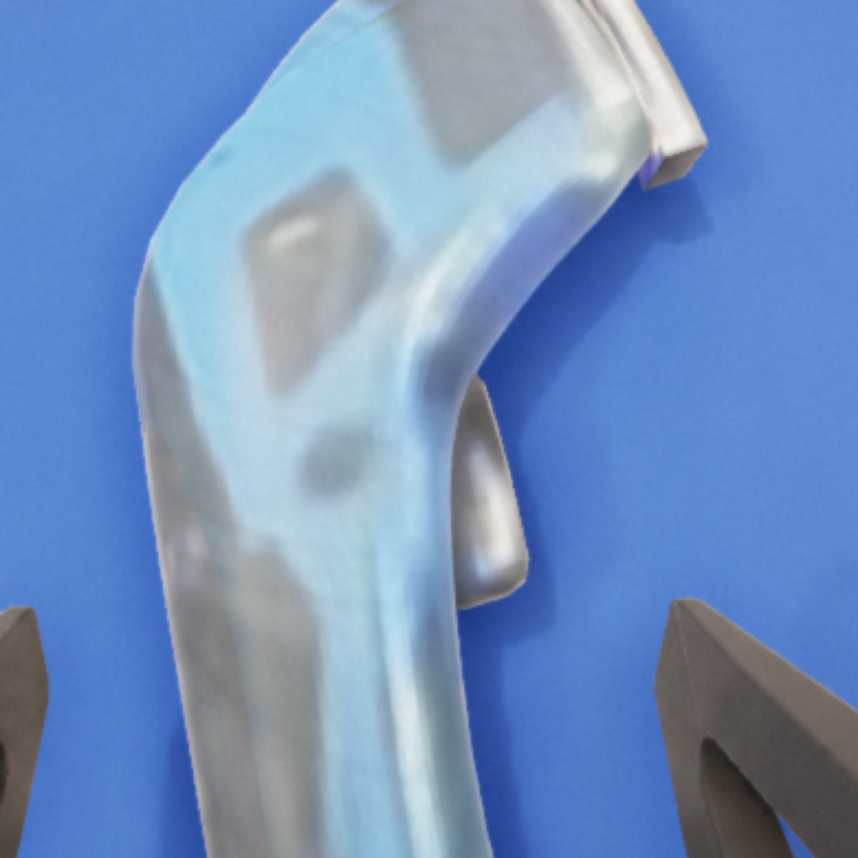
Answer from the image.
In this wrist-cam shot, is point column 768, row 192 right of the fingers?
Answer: Yes
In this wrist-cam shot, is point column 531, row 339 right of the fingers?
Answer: Yes
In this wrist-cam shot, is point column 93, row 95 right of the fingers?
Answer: No
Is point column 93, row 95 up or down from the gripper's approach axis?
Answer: up
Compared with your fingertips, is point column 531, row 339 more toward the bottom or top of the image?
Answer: Top
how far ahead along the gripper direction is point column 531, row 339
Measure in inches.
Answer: 2.6
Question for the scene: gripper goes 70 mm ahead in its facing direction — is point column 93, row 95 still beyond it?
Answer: Yes
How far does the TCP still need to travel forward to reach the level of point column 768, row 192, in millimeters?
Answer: 85
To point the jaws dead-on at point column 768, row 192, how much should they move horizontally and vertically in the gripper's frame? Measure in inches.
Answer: right 2.9, then up 1.0
